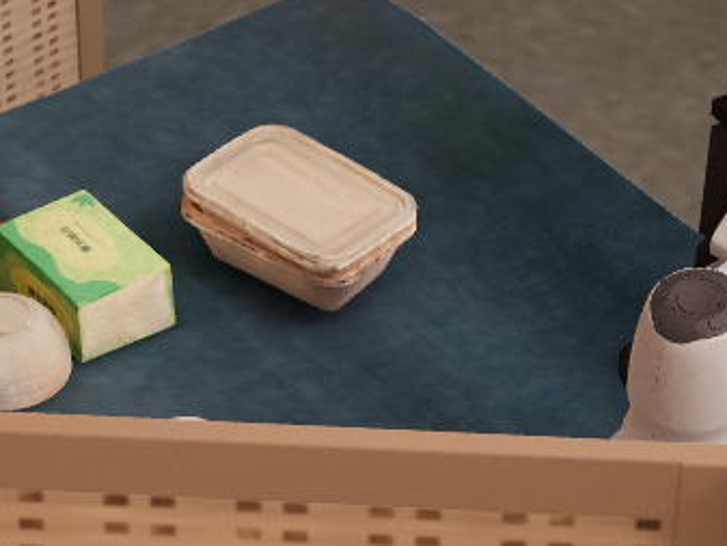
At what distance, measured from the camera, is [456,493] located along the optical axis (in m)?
1.667

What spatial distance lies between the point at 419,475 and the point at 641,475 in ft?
0.324

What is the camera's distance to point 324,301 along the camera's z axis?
3224mm

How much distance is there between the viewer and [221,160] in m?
3.279

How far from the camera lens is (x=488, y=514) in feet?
5.534

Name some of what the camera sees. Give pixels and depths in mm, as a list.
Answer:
- beige lidded food container [344,266]: 3176 mm
- beige food tray [221,242]: 3258 mm
- green tissue pack [111,273]: 3162 mm

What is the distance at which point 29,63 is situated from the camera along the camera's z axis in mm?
4046

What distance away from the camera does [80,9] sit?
405.3cm

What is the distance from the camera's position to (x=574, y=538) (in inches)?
66.69

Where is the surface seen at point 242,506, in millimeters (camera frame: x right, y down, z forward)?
(-55, 106, 1687)

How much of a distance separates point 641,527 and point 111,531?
0.242 meters

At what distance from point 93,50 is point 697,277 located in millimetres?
1548

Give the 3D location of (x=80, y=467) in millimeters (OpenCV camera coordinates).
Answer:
(-127, 87, 1664)

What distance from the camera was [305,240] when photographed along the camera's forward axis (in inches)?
125.83

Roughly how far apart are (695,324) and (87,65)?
158.6cm
